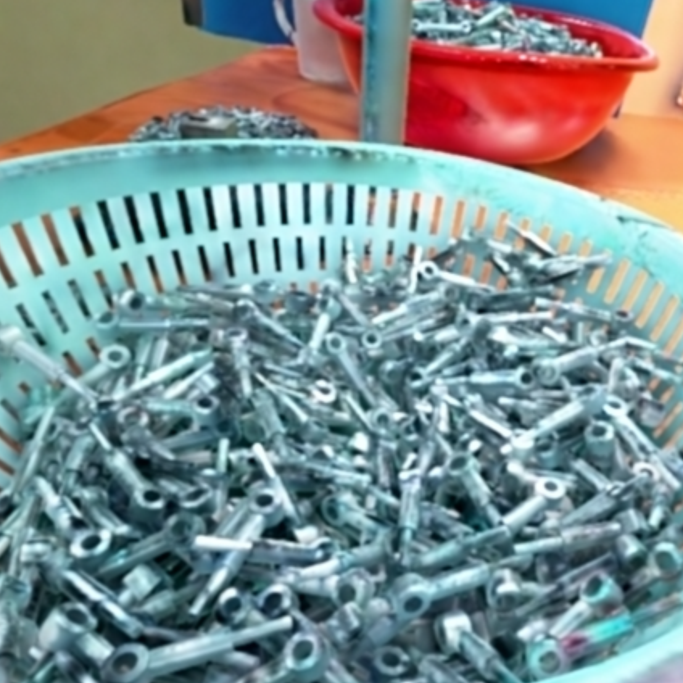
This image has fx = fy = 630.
> Is the point at (x=609, y=527) or is the point at (x=524, y=258) the farther one from the camera? Reply in plain English.
The point at (x=524, y=258), it's more distant.
> Tell me if the point at (x=569, y=266) is beyond 20 inches from the camera. Return a boolean.
false
> Which is closer: the point at (x=406, y=221), the point at (x=95, y=324)? Reply in plain English.
The point at (x=95, y=324) is the nearer one.
> Please report the distance between the lens and the point at (x=21, y=633). Reply in plain English.
I'd estimate 6.9 inches.
> From the camera's point of view, is the point at (x=418, y=538) more than 5 inches away? Return a boolean.
true
